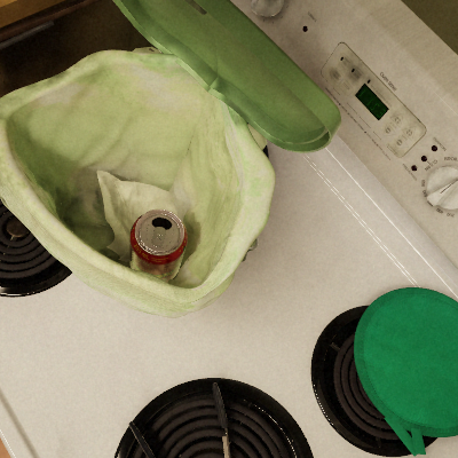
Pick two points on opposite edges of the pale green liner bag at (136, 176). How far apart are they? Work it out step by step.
True size ≈ 28.1 cm
Opposite edges: (36, 82), (235, 269)
Size in pixels = √((235 - 36)² + (269 - 82)²) = 273 px
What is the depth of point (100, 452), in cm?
62.9
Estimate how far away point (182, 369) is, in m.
0.68
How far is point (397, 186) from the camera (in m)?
0.65
